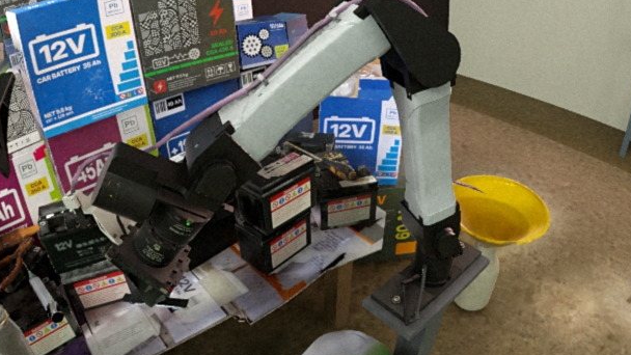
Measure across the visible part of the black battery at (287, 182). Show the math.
True size ≈ 14.3 cm
Edge pixels: (239, 212), (316, 165)
Apparent size = √((316 - 239)² + (212 - 165)²) = 90 px
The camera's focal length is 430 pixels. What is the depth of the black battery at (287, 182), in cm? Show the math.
Depth = focal length × true size / apparent size = 430 × 14.3 / 90 = 68.3 cm
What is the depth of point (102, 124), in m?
0.735
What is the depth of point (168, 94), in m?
0.794
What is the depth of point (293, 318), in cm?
102.7
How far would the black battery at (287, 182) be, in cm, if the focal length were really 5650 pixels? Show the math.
Depth = focal length × true size / apparent size = 5650 × 14.3 / 90 = 897.7 cm
